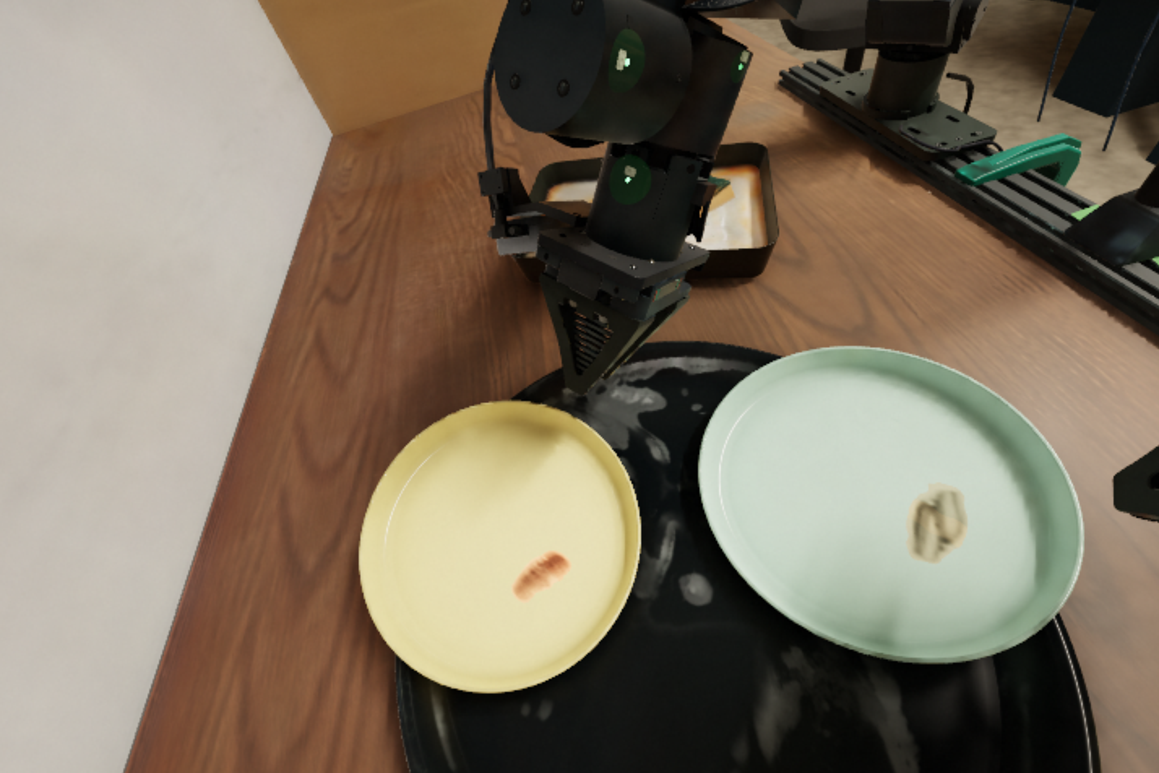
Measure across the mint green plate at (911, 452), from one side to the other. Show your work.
Actual span: about 18.2 cm
Opposite edges: (824, 638), (957, 372)
Apparent span = sqrt((957 - 824)^2 + (638 - 372)^2) = 297 px
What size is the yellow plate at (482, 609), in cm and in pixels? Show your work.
Actual span: about 18.6 cm
Opposite edges: (394, 651), (605, 441)
Apparent span = sqrt((605 - 394)^2 + (651 - 441)^2) = 298 px
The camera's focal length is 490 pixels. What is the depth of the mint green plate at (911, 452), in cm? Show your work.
Depth = focal length * actual span / apparent span = 490 * 18.2 / 297 = 30.0 cm
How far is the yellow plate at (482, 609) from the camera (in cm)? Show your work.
Depth = focal length * actual span / apparent span = 490 * 18.6 / 298 = 30.6 cm
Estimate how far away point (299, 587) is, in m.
0.363
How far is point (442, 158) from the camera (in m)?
0.801
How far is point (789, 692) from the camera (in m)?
0.257
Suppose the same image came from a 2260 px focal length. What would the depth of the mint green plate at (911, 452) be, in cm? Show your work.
Depth = focal length * actual span / apparent span = 2260 * 18.2 / 297 = 138.5 cm
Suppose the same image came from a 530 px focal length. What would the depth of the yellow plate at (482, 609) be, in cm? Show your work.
Depth = focal length * actual span / apparent span = 530 * 18.6 / 298 = 33.1 cm
